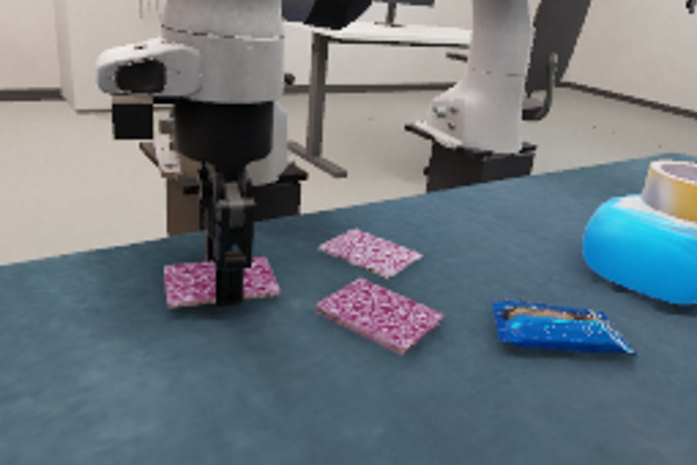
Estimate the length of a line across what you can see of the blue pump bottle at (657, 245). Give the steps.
True span ≈ 8.4 cm
Edges: (644, 292), (666, 214)
Span in pixels = √((666 - 644)² + (292 - 214)²) = 81 px
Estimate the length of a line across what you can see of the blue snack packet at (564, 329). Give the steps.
True span ≈ 10.7 cm
Edges: (494, 320), (622, 337)
Span in pixels = √((622 - 494)² + (337 - 320)²) = 129 px
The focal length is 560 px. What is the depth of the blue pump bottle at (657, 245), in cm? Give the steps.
Depth = focal length × true span / span in pixels = 560 × 8.4 / 81 = 58.1 cm
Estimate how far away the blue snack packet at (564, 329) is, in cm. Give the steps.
Depth = focal length × true span / span in pixels = 560 × 10.7 / 129 = 46.4 cm
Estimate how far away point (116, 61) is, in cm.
37.2
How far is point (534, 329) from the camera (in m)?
0.457
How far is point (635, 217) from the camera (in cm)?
57.2
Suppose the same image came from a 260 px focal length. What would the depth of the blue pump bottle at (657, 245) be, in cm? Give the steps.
Depth = focal length × true span / span in pixels = 260 × 8.4 / 81 = 27.0 cm
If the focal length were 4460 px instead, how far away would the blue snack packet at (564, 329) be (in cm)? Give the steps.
Depth = focal length × true span / span in pixels = 4460 × 10.7 / 129 = 369.9 cm
